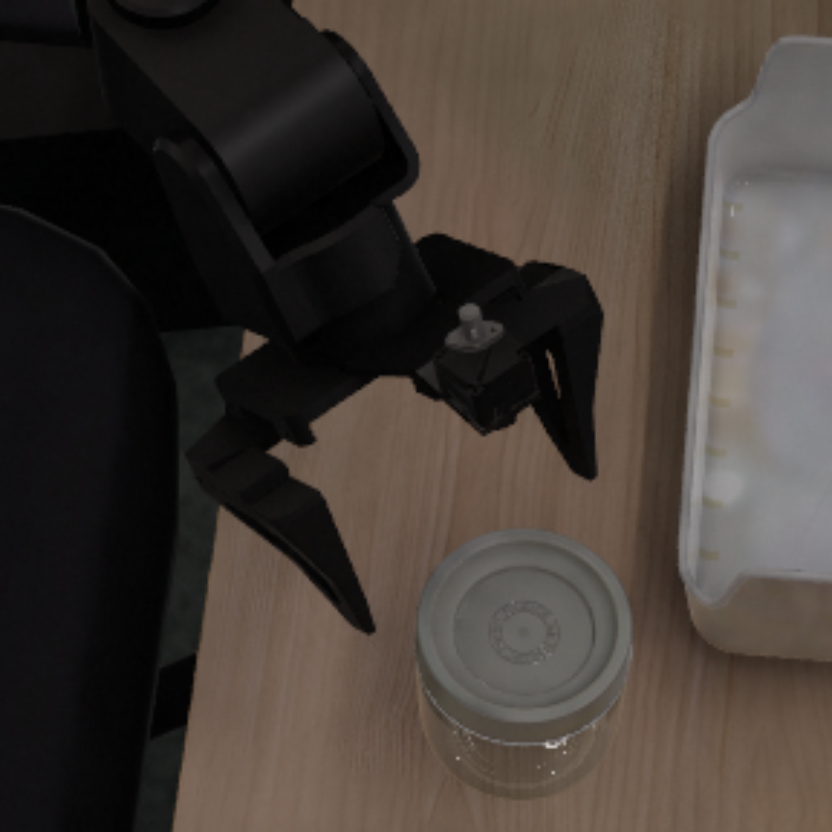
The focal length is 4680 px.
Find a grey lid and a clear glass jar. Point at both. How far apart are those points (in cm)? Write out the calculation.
Grey lid: pixel (530, 663), depth ≈ 170.7 cm
Clear glass jar: pixel (533, 775), depth ≈ 173.1 cm
Gap in the image plane ≈ 4.3 cm
Depth gap = 173.1 - 170.7 = 2.4 cm
Straight-line distance = sqrt(gap in the image plane^2 + depth gap^2) = sqrt(4.3^2 + 2.4^2) = 4.9 cm
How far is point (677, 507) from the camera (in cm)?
182.3
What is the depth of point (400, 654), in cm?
179.8
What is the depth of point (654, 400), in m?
1.84
